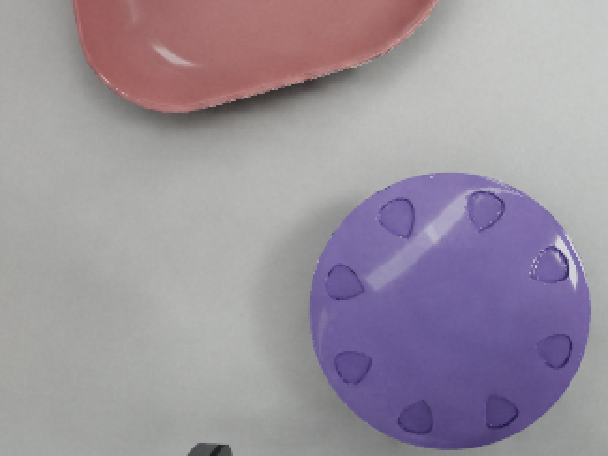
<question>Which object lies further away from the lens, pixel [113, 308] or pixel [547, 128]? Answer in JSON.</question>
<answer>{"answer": "pixel [113, 308]"}</answer>
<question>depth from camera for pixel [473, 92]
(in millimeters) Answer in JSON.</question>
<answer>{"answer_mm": 219}</answer>
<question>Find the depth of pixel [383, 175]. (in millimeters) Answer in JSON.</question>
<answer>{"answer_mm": 227}</answer>
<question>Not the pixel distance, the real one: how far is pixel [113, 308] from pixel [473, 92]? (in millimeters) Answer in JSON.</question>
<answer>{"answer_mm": 155}</answer>
